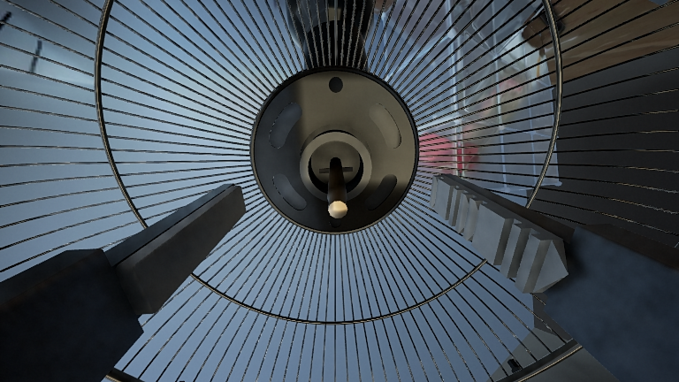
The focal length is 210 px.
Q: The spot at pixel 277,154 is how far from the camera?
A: ~143 mm.
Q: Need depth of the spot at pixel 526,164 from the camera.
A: ~142 mm.
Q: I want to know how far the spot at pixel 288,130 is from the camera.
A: ~140 mm.
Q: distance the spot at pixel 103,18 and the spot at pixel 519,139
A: ~1570 mm.
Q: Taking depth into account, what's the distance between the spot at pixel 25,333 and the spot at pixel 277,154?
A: ~126 mm.
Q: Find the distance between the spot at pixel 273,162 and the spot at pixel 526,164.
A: ~173 mm.
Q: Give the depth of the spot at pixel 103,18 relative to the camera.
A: ~106 mm.
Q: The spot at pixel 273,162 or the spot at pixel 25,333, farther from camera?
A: The spot at pixel 273,162.
